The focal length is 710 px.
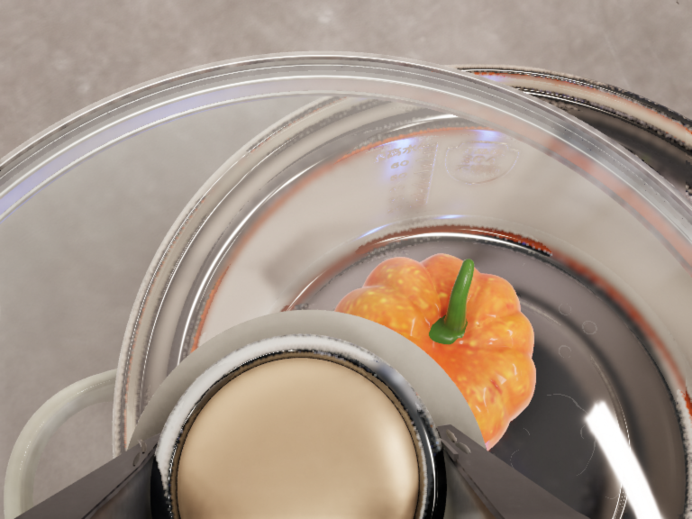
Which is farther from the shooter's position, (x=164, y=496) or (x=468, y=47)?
(x=468, y=47)

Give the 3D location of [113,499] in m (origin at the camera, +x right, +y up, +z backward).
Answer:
(-0.032, -0.032, -0.096)

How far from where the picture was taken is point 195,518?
4.12 inches

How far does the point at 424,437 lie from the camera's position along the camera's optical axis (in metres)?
0.110

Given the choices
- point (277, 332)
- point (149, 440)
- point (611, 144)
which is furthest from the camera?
point (611, 144)

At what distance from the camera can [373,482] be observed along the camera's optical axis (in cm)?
10.6

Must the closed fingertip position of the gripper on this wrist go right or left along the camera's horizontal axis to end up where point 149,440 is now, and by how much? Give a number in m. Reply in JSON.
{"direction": "left", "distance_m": 0.025}

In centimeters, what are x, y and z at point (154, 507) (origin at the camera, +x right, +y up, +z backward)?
(-2.9, -3.7, -10.6)

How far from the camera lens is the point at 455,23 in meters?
0.446

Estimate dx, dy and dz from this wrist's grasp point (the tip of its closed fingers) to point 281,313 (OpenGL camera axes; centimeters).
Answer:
(-0.6, 2.5, -1.8)

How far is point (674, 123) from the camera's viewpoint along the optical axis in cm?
25.3

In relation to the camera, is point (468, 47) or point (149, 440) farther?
point (468, 47)

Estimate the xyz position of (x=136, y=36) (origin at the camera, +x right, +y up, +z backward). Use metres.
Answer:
(-0.130, 0.138, -0.441)

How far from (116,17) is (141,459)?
1.315 ft

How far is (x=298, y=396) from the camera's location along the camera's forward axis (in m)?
0.110

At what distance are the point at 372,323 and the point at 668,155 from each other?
16.5cm

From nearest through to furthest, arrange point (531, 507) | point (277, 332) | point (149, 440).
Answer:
point (531, 507), point (149, 440), point (277, 332)

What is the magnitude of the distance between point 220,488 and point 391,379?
31 millimetres

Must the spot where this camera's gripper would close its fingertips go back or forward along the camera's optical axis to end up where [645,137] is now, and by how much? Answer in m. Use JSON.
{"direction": "forward", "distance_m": 0.133}

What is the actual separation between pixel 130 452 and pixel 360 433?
3.7 cm

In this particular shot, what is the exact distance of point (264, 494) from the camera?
0.342ft

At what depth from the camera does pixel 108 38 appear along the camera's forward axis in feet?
1.446

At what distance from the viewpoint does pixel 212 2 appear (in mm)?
453

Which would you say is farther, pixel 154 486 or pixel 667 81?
pixel 667 81

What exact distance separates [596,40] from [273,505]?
0.412 m

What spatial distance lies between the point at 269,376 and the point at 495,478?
37 millimetres

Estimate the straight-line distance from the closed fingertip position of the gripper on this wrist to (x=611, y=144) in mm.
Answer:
117
